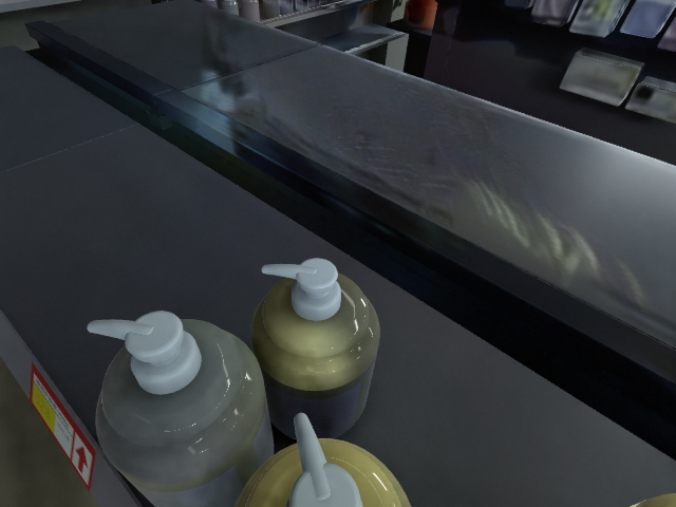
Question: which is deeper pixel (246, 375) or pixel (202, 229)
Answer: pixel (202, 229)

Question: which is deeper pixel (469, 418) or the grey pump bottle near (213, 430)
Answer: pixel (469, 418)

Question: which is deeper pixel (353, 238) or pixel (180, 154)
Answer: pixel (180, 154)

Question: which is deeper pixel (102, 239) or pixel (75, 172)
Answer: pixel (75, 172)

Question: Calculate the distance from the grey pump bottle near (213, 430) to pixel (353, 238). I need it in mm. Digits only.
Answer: 315

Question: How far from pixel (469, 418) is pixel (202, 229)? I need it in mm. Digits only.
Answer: 331

